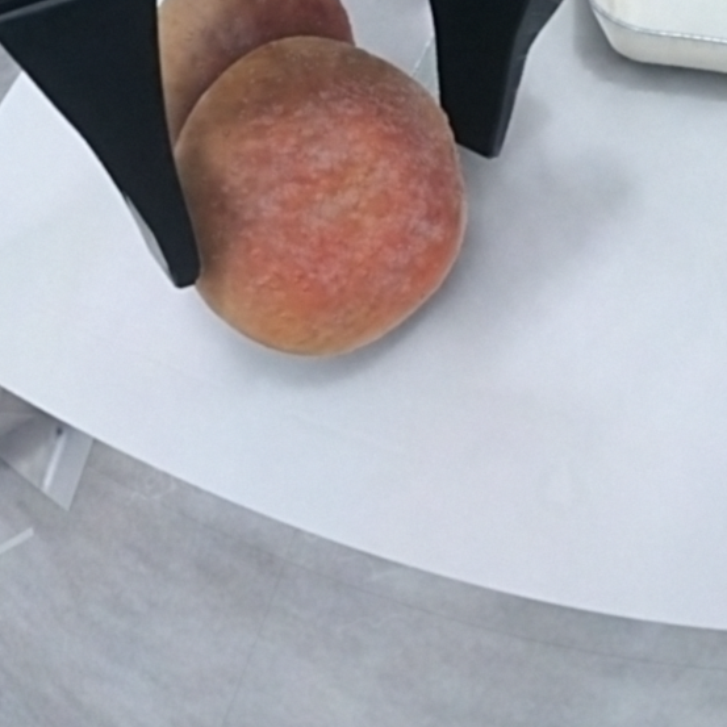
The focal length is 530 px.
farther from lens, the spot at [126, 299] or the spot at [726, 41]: The spot at [126, 299].
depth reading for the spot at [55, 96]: 6.4 centimetres.
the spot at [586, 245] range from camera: 16.3 centimetres.
